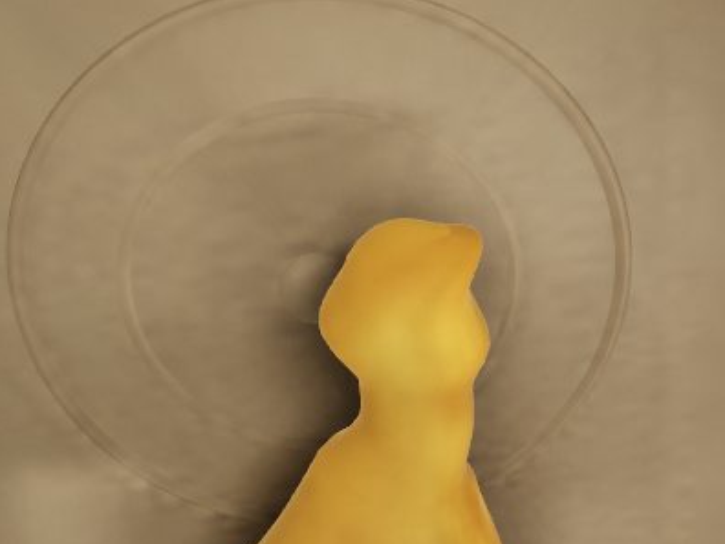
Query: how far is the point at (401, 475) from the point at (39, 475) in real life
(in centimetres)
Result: ~4.5 centimeters
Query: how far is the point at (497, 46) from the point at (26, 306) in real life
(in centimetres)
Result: ~5.3 centimeters
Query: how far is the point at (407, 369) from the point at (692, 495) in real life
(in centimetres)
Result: ~4.8 centimeters
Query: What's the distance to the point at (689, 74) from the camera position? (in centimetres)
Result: ~11.6 centimeters
